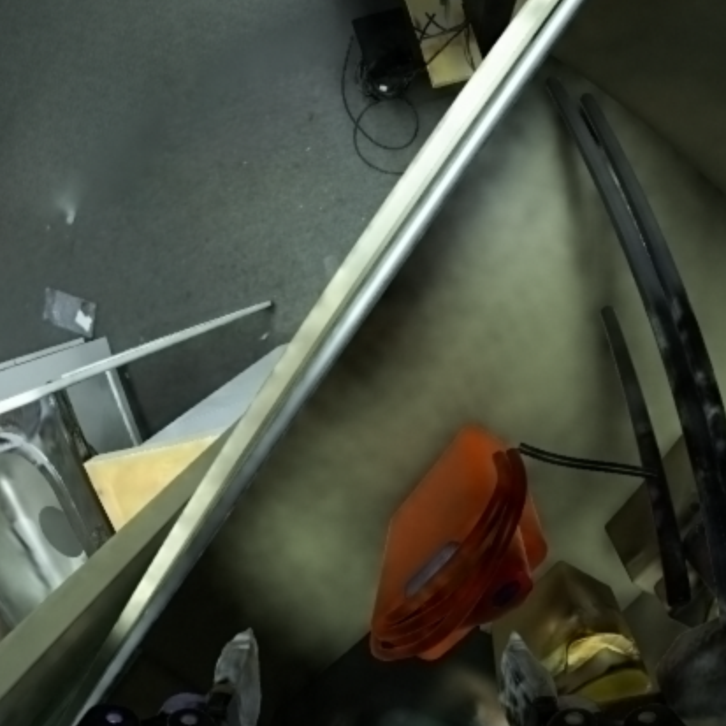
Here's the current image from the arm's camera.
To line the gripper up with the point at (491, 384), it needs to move 7.1 centimetres to the right.
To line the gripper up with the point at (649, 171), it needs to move 17.3 centimetres to the right.
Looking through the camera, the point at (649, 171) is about 28.4 centimetres away.
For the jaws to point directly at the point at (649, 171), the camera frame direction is up.
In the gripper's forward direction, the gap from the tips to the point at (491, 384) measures 15.5 centimetres.
